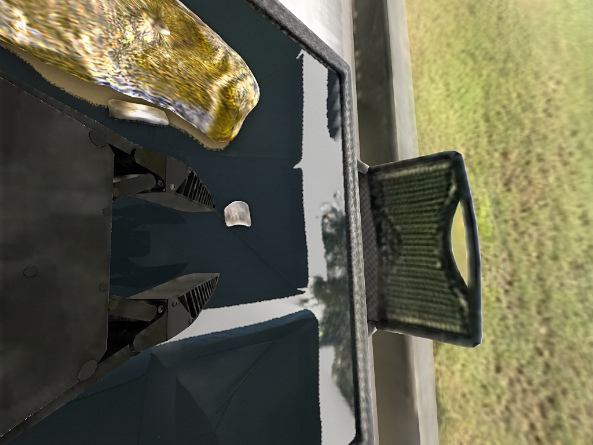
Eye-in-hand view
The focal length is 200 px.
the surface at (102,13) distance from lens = 16.7cm
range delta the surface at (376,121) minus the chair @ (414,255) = 116.3cm
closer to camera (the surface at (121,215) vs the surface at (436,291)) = The surface at (121,215)
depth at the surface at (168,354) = 19.4cm
